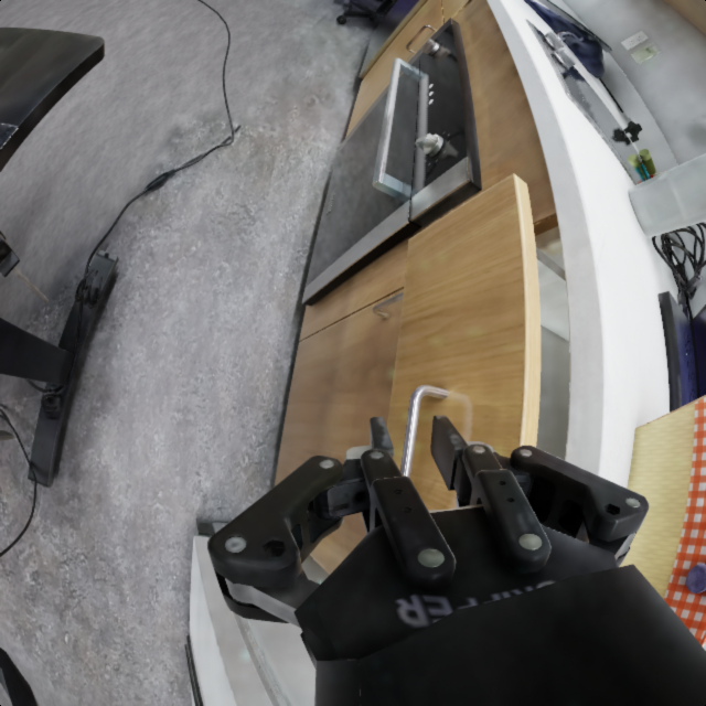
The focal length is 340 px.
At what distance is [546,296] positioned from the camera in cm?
34.0

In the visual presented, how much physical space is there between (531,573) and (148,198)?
1.16 metres

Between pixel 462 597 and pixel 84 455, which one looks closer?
pixel 462 597

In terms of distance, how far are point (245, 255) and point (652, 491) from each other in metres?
1.05

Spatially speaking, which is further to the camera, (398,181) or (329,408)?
(329,408)

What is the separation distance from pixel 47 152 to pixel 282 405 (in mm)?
1189

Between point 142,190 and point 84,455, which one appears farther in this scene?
point 142,190

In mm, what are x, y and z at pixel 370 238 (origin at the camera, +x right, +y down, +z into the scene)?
(30, -199, 576)

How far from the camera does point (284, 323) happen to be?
1.01 meters

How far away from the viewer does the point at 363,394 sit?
0.52m

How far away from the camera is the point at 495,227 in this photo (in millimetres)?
244

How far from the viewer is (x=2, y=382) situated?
0.59m

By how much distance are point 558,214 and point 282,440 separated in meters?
0.77

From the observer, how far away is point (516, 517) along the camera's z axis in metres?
0.08

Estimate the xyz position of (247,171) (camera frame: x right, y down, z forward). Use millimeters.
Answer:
(-356, -613, 1014)

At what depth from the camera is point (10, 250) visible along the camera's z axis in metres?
0.18

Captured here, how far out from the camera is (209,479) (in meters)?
0.84
